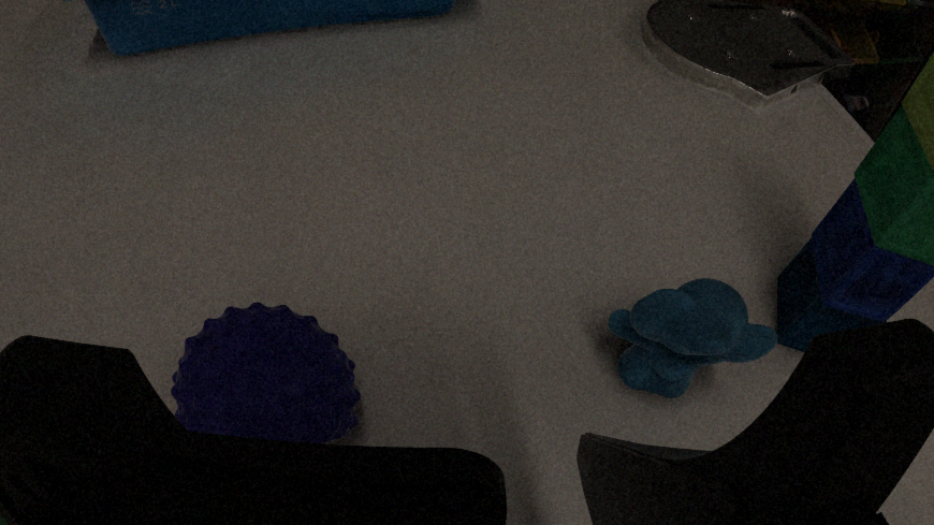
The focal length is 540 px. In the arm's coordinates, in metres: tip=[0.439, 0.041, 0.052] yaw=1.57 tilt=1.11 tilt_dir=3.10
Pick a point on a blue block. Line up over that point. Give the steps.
Blue block: pixel (861, 289)
Spot straight below the gripper: (446, 502)
Offset right in the picture ≈ 0.222 m
Offset up in the picture ≈ 0.073 m
Picture right, in the arm's axes = (cos(yaw), sin(yaw)) = (cos(1.57), sin(1.57)) = (0.001, 1.000)
Picture up, in the arm's axes = (-sin(yaw), cos(yaw)) = (-1.000, 0.001)
Move = offset right × picture right + offset up × picture up = 0.222 × (0.001, 1.000) + 0.073 × (-1.000, 0.001) = (-0.073, 0.222) m
New position = tip + move = (0.439, 0.041) + (-0.073, 0.222) = (0.366, 0.263) m
Length of the move = √((-0.073)² + 0.222²) = 0.234 m
Lined up before the move (within 0.02 m)? 0.234 ≥ 0.02, so no
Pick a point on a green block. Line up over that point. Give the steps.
Green block: pixel (894, 216)
Spot straight below the gripper: (446, 502)
Offset right in the picture ≈ 0.210 m
Offset up in the picture ≈ 0.083 m
Picture right, in the arm's axes = (cos(yaw), sin(yaw)) = (cos(1.57), sin(1.57)) = (0.001, 1.000)
Picture up, in the arm's axes = (-sin(yaw), cos(yaw)) = (-1.000, 0.001)
Move = offset right × picture right + offset up × picture up = 0.210 × (0.001, 1.000) + 0.083 × (-1.000, 0.001) = (-0.083, 0.210) m
New position = tip + move = (0.439, 0.041) + (-0.083, 0.210) = (0.356, 0.251) m
Length of the move = √((-0.083)² + 0.210²) = 0.226 m
Lined up before the move (within 0.02 m)? 0.226 ≥ 0.02, so no
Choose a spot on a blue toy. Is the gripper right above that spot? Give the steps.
Blue toy: pixel (685, 321)
Spot straight below the gripper: (446, 502)
Offset right in the picture ≈ 0.100 m
Offset up in the picture ≈ 0.060 m
Picture right, in the arm's axes = (cos(yaw), sin(yaw)) = (cos(1.57), sin(1.57)) = (0.001, 1.000)
Picture up, in the arm's axes = (-sin(yaw), cos(yaw)) = (-1.000, 0.001)
Move = offset right × picture right + offset up × picture up = 0.100 × (0.001, 1.000) + 0.060 × (-1.000, 0.001) = (-0.060, 0.100) m
New position = tip + move = (0.439, 0.041) + (-0.060, 0.100) = (0.379, 0.141) m
Length of the move = √((-0.060)² + 0.100²) = 0.117 m
Lined up (within 0.02 m)? 0.117 ≥ 0.02, so no
